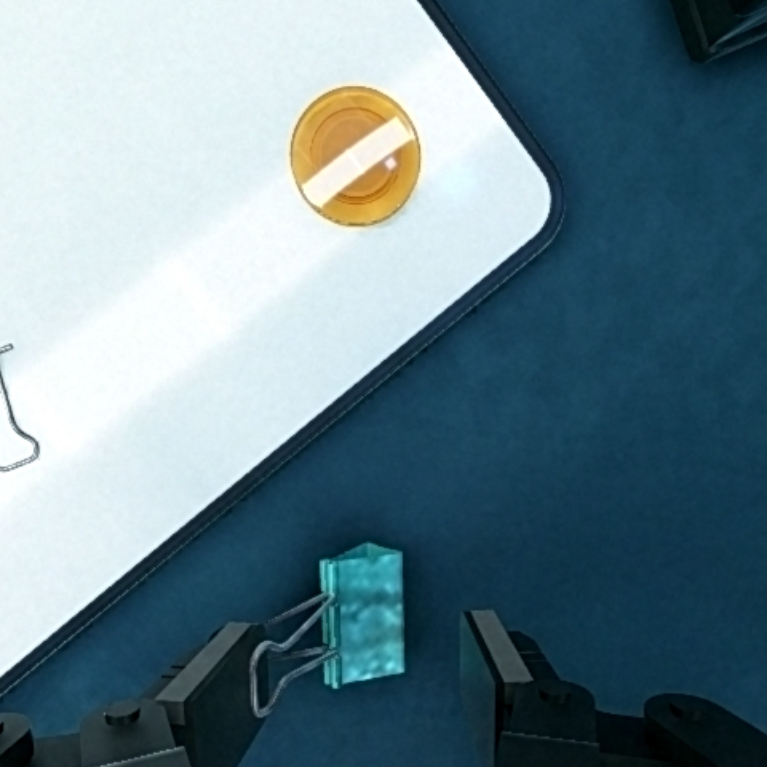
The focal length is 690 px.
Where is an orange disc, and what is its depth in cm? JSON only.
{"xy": [342, 131], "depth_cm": 15.6}
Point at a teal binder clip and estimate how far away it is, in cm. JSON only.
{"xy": [376, 631], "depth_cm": 17.3}
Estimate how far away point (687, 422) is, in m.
0.18
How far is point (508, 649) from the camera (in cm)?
12.8
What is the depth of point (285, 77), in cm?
15.9
